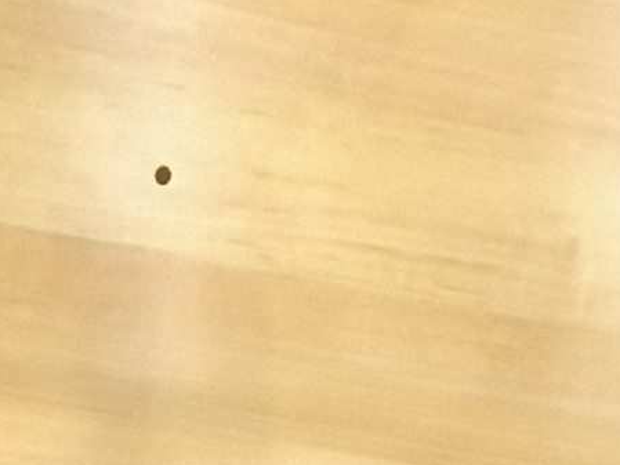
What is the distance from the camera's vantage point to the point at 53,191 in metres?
0.29

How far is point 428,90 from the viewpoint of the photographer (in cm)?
29.1

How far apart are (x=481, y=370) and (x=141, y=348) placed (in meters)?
0.10

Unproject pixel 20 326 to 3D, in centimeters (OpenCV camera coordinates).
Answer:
(-8.6, 2.8, 29.2)

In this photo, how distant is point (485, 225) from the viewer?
0.979ft

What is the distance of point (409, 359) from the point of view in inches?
11.94

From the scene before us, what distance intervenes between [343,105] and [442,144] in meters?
0.03

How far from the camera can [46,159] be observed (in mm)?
285

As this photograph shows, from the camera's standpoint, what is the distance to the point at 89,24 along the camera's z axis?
280mm

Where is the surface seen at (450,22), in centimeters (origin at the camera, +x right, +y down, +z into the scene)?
(3.9, -5.9, 28.8)

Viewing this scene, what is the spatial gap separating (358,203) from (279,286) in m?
0.03

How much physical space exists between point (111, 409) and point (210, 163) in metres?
0.08

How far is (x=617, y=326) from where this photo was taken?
307 millimetres

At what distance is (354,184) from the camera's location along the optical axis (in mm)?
293

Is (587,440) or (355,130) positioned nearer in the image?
(355,130)

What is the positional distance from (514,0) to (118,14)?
11.1 centimetres

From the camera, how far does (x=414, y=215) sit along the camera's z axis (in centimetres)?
29.6

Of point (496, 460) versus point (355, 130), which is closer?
point (355, 130)

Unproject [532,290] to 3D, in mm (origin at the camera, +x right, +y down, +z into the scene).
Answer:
(66, 17, 303)

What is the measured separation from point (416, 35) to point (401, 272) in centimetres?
6.8
